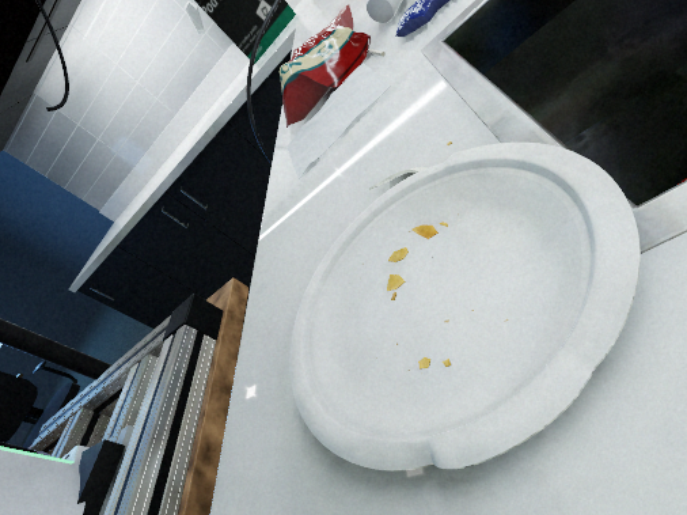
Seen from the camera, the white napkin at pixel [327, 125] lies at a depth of 394 mm.
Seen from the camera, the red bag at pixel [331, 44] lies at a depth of 469 mm.
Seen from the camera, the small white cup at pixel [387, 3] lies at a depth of 447 mm.
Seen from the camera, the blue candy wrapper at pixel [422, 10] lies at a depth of 363 mm.
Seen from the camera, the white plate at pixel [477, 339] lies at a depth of 136 mm.
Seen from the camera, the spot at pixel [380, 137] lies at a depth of 297 mm.
